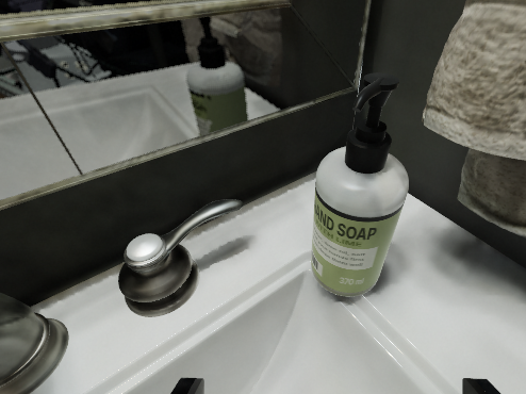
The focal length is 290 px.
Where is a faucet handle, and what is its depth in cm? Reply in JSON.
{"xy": [146, 249], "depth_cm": 23.1}
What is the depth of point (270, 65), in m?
0.257
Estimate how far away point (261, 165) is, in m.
0.338
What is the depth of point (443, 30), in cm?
26.6
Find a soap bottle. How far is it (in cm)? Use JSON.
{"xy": [366, 213], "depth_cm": 19.3}
